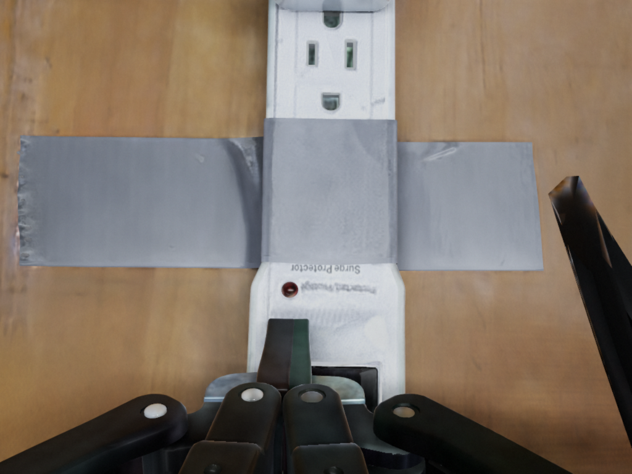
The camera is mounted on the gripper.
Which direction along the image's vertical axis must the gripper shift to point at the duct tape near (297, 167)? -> up
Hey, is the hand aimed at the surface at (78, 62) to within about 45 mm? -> nope
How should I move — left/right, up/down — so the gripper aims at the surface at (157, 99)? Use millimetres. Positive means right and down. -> [-52, -57]
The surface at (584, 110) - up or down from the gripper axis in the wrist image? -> up
